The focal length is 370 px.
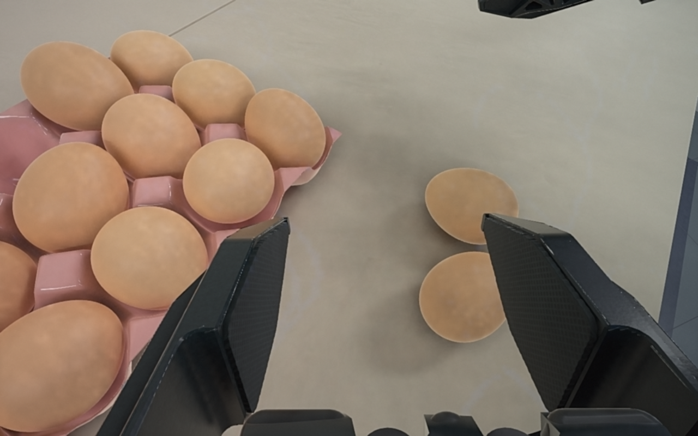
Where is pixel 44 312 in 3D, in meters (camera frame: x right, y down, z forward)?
(-0.107, 0.033, 0.129)

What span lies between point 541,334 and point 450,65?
11.74 inches

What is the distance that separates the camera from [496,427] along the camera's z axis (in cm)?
17.7

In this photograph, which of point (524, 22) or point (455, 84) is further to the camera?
point (524, 22)

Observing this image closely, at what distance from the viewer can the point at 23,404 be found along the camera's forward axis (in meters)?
0.116

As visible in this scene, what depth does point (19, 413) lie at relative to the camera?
11.6 centimetres

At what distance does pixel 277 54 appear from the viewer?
30.1 centimetres

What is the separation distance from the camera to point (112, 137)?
16.9 cm

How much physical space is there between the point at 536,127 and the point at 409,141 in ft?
0.360

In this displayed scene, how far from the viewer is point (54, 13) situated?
29.4 cm

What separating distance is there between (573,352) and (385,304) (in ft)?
0.464

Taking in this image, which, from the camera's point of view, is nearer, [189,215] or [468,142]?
[189,215]

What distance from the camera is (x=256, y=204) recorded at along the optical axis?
172 mm

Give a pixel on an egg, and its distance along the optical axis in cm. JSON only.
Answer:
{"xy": [467, 190], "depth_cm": 19.9}

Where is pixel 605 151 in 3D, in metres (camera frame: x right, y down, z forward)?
(0.203, -0.052, 0.289)

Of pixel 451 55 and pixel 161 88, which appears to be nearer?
pixel 161 88

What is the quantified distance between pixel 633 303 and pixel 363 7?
1.186 feet

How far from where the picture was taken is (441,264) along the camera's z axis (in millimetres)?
184
